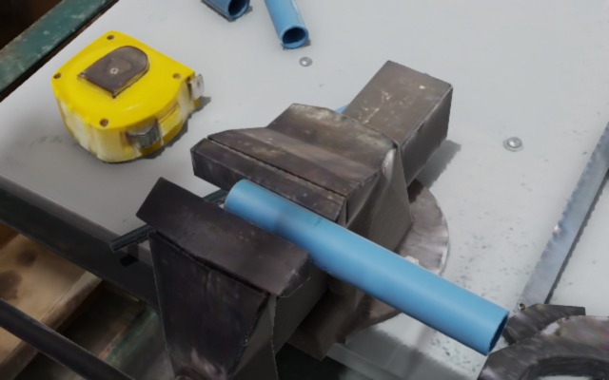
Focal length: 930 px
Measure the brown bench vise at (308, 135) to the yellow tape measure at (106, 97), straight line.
Approx. 0.171 metres

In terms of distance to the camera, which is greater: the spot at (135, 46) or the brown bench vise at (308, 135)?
The spot at (135, 46)

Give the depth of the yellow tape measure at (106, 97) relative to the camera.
Approx. 0.587 metres

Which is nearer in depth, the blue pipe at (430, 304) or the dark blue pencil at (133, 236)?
The blue pipe

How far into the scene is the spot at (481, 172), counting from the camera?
Approx. 0.588 metres

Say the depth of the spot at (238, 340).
Approx. 0.416 metres

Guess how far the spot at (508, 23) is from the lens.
Approx. 0.683 metres

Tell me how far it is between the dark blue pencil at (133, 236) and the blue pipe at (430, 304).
Approx. 0.232 metres

